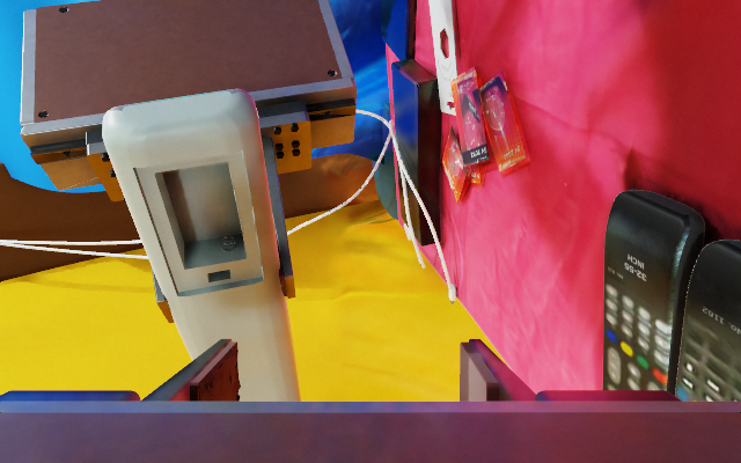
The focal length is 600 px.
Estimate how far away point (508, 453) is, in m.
0.077
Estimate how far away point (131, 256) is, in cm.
69.4
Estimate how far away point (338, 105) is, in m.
0.289
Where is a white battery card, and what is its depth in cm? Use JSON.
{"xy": [438, 14], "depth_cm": 46.5}
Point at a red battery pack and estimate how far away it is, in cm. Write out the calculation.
Position in the image: (501, 108)
Endpoints: (488, 81), (513, 165)
Size in pixels = sqrt((513 - 488)**2 + (165 - 81)**2) = 88 px
Real size ~ 6.1 cm
Depth = focal length * real size / size in pixels = 600 * 6.1 / 88 = 41.6 cm
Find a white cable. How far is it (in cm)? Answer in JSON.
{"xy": [450, 286], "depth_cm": 56.6}
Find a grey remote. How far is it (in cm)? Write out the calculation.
Position in the image: (208, 169)
Endpoints: (150, 262), (276, 243)
Size in pixels = sqrt((276 - 150)**2 + (262 - 243)**2) = 127 px
Real size ~ 4.7 cm
Depth = focal length * real size / size in pixels = 600 * 4.7 / 127 = 22.2 cm
